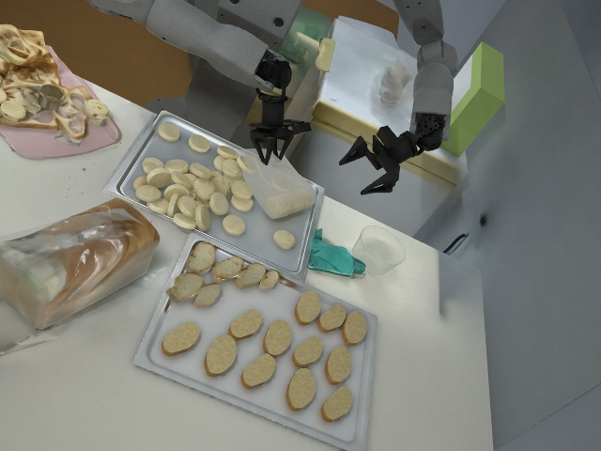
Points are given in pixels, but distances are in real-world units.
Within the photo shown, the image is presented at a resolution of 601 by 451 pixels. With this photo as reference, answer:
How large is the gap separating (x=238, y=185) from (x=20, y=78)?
21.42 inches

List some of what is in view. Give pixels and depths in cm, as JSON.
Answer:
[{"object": "bread round", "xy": [14, 115], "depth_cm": 132.1}, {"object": "bread loaf", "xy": [100, 241], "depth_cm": 107.7}, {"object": "clear container", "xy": [379, 243], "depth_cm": 157.7}, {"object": "baguette slice", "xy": [191, 281], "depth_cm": 124.8}]

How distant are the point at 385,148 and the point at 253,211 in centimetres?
34.4

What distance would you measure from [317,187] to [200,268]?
475 mm

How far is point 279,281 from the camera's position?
54.03 inches

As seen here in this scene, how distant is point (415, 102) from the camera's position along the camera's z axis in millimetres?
1503

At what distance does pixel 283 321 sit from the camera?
1284mm

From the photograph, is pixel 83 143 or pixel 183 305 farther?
pixel 83 143

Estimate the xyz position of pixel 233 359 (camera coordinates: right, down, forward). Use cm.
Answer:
(-12.7, 25.2, 117.2)

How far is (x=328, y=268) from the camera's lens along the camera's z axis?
57.02 inches

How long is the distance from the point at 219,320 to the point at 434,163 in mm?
1033

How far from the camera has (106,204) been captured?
114.0 cm

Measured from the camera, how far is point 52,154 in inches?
52.10

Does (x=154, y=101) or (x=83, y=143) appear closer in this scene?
(x=83, y=143)

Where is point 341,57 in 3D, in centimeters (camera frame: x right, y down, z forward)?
(14.1, -57.9, 214.9)

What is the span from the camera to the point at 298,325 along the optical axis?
4.314 ft

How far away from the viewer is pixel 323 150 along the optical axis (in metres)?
2.021

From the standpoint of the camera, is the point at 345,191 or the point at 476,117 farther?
the point at 345,191
